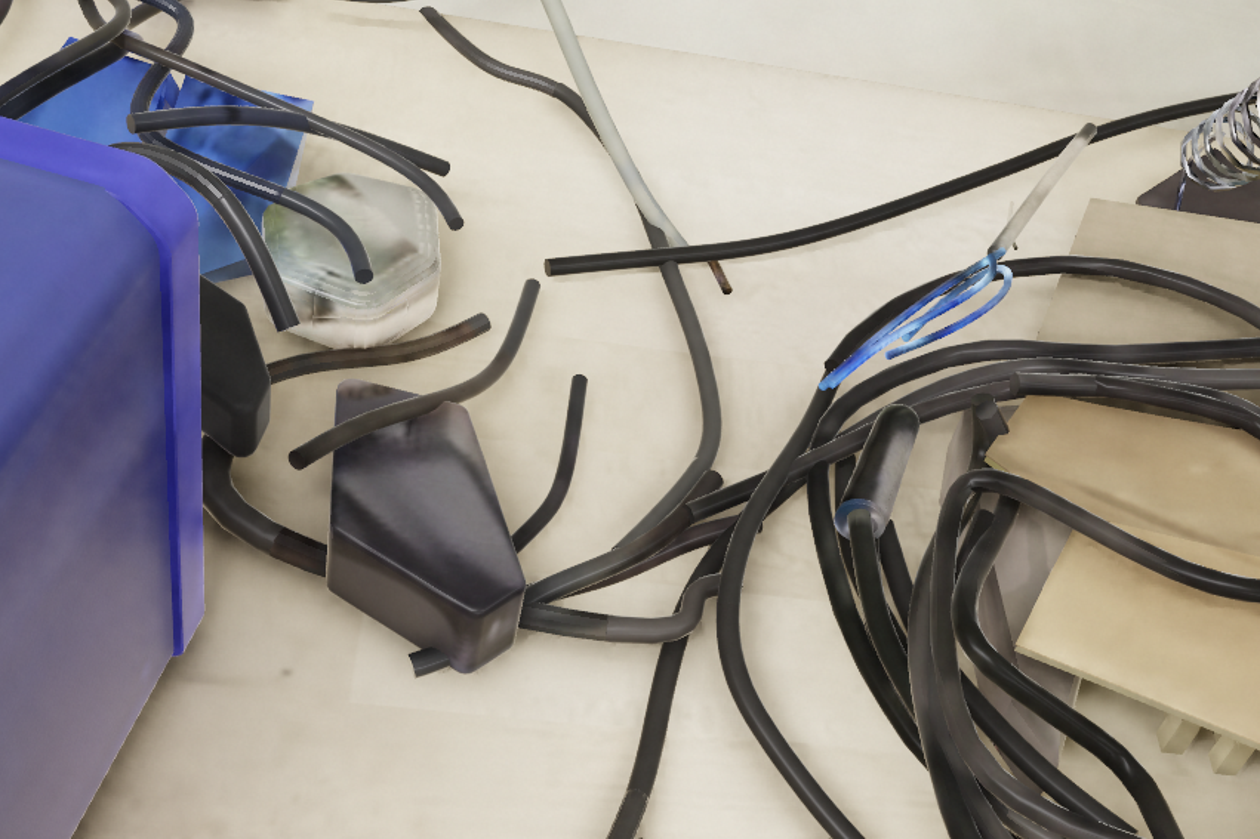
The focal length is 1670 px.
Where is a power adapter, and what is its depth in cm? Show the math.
Position in the image: (440, 555)
Opposite edges: (325, 582), (506, 521)
Span in pixels = √((506 − 325)² + (582 − 521)²) = 191 px
Actual span ≈ 4.7 cm
Distance from the camera = focal length × actual span / span in pixels = 1670 × 4.7 / 191 = 41.1 cm
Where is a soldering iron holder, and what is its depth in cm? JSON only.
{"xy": [1238, 193], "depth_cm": 63.0}
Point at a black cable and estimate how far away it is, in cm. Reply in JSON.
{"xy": [736, 674], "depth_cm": 41.2}
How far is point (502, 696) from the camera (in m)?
0.408
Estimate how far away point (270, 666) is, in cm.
40.1
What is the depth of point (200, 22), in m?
0.581
